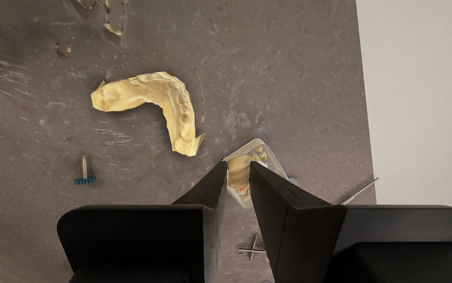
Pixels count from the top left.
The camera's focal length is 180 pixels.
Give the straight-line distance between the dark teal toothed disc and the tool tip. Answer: 11.5 cm
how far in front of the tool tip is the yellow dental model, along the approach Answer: 1.2 cm
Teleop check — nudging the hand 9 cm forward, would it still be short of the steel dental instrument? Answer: no
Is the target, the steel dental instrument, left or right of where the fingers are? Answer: right
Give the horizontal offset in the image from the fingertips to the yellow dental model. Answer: 7.0 cm left
